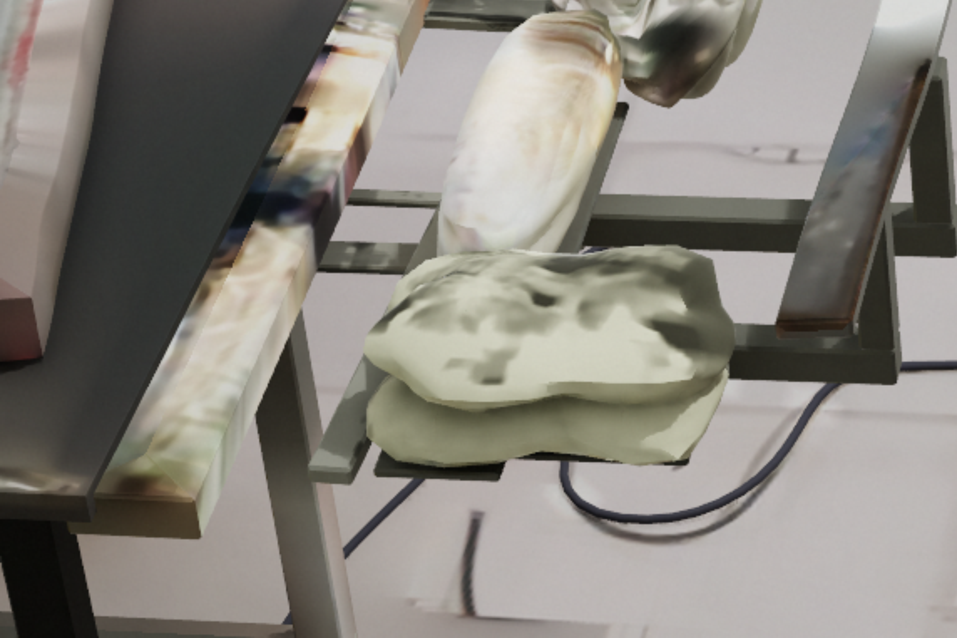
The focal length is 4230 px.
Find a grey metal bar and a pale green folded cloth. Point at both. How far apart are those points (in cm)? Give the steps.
Grey metal bar: at (889, 108), depth ≈ 230.8 cm
Pale green folded cloth: at (512, 313), depth ≈ 230.2 cm
Offset across the image ≈ 23.4 cm
Depth offset = 230.8 − 230.2 = 0.6 cm
Total distance = √(offset across the image² + depth offset²) = √(23.4² + 0.6²) = 23.4 cm
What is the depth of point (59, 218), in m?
2.42
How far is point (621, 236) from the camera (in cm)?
249.5
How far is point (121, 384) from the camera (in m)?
2.32
